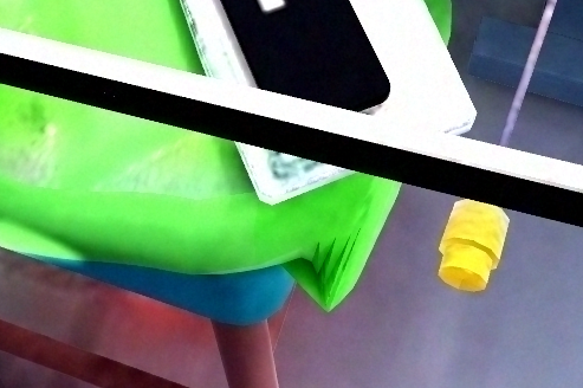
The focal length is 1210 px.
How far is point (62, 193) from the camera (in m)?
0.791
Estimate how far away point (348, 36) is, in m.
0.781
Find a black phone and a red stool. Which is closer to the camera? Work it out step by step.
Black phone: pixel (312, 63), depth ≈ 77.3 cm
Red stool: pixel (246, 375), depth ≈ 109.8 cm
Compare the depths: 77.3 < 109.8
Closer: black phone
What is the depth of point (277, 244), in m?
0.811
